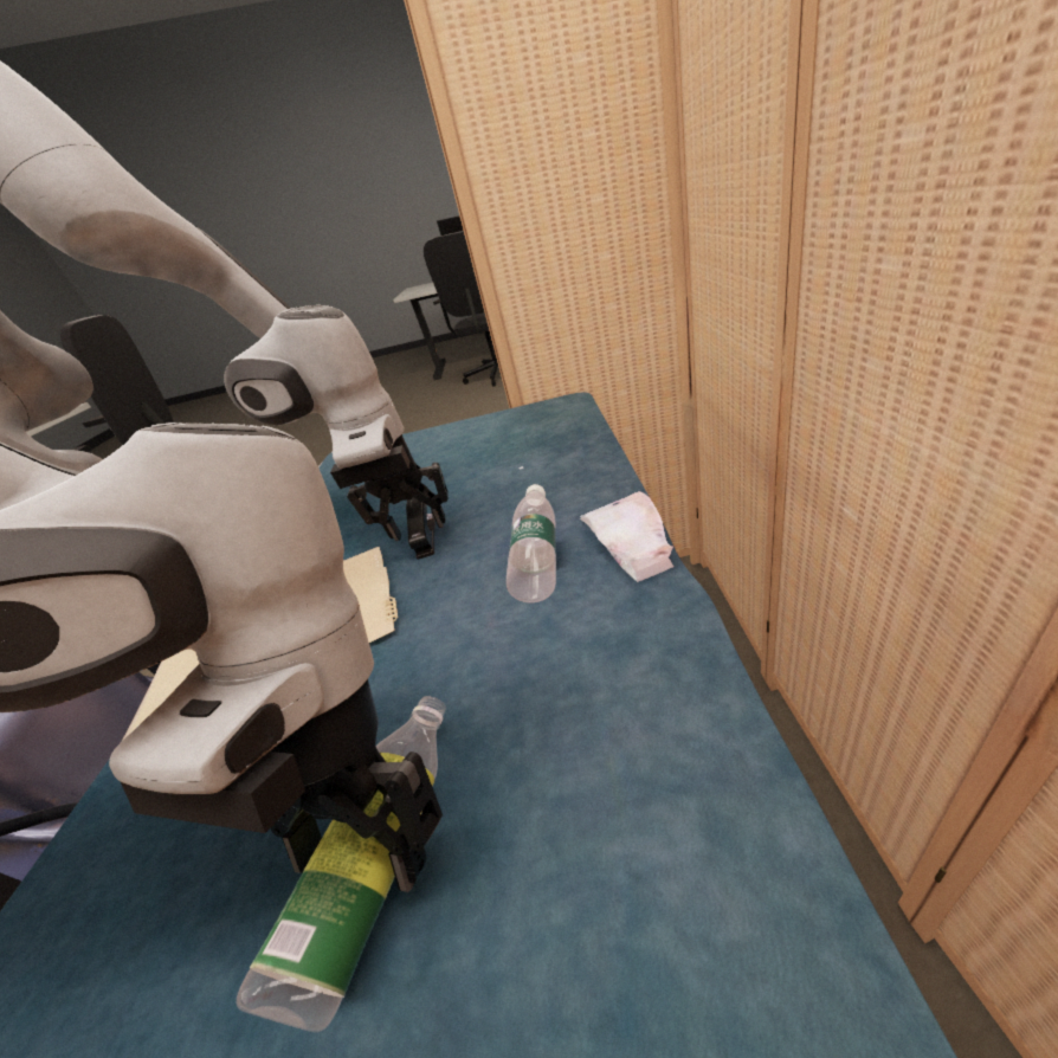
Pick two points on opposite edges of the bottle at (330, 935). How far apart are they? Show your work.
Real size ~ 6.0 cm
Endpoints: (281, 911), (362, 951)
Size in pixels = sqrt((362 - 281)**2 + (951 - 911)**2) = 90 px
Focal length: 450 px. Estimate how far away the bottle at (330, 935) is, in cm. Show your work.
Distance = focal length * real size / size in pixels = 450 * 6.0 / 90 = 30.0 cm
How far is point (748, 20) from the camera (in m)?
0.627
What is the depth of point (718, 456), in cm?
118.1
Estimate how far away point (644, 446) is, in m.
1.355
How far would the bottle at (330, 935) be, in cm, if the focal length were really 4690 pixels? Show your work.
Distance = focal length * real size / size in pixels = 4690 * 6.0 / 90 = 312.7 cm
